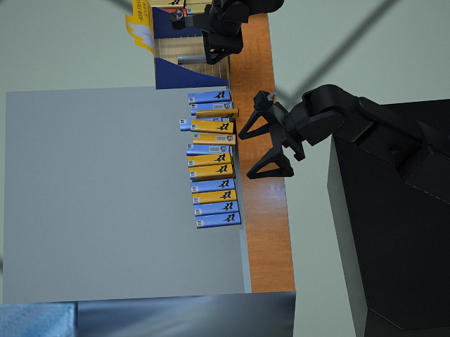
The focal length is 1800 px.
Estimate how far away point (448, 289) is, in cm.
377.2
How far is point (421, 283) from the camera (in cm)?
378.0
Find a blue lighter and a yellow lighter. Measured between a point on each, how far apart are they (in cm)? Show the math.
Blue lighter: pixel (207, 188), depth: about 328.6 cm
Yellow lighter: pixel (204, 140), depth: about 335.4 cm
Difference in the image plane: about 8.9 cm
Depth difference = 335.4 - 328.6 = 6.8 cm
Distance = sqrt(difference in the image plane^2 + depth difference^2) = sqrt(8.9^2 + 6.8^2) = 11.2 cm
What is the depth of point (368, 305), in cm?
374.5
